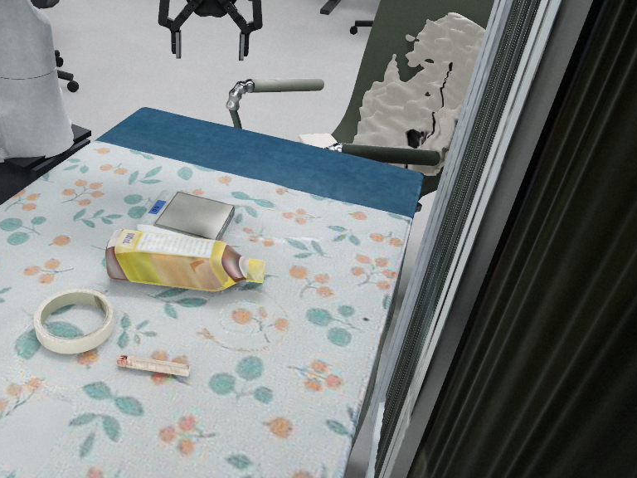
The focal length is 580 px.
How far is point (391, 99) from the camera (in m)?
1.56
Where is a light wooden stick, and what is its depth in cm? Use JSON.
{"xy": [128, 363], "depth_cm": 65.2}
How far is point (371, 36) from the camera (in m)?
1.65
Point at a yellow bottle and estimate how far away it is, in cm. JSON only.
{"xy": [159, 260], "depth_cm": 73.9}
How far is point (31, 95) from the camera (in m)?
0.96
